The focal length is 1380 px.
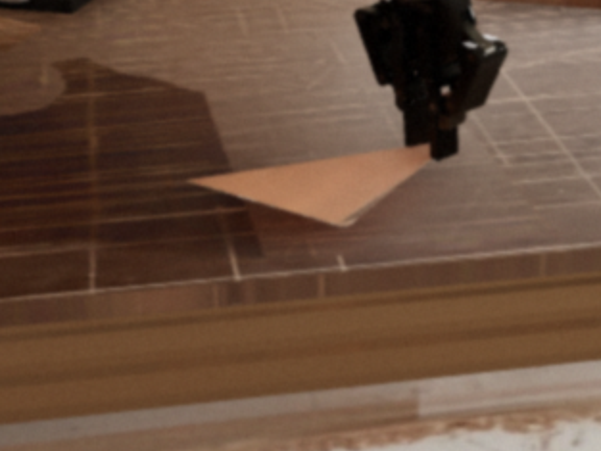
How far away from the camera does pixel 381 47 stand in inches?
39.50

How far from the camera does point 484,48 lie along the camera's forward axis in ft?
3.007

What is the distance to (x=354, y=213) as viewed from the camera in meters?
0.915

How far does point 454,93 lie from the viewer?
94.3 cm

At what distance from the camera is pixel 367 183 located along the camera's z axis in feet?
3.141

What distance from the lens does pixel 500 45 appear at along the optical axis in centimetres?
92.1
